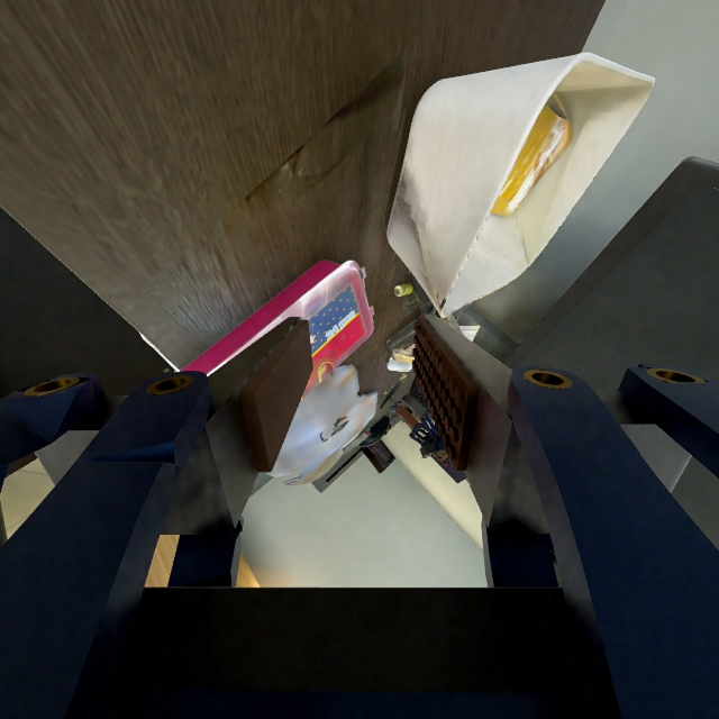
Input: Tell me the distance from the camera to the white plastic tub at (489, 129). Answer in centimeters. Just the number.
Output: 13.7
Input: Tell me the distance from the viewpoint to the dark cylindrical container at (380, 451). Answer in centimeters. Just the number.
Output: 87.6
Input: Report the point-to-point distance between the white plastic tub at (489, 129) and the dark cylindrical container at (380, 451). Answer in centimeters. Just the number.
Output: 84.4
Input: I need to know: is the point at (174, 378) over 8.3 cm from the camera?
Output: no
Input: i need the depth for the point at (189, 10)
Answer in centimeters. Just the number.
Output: 9.6
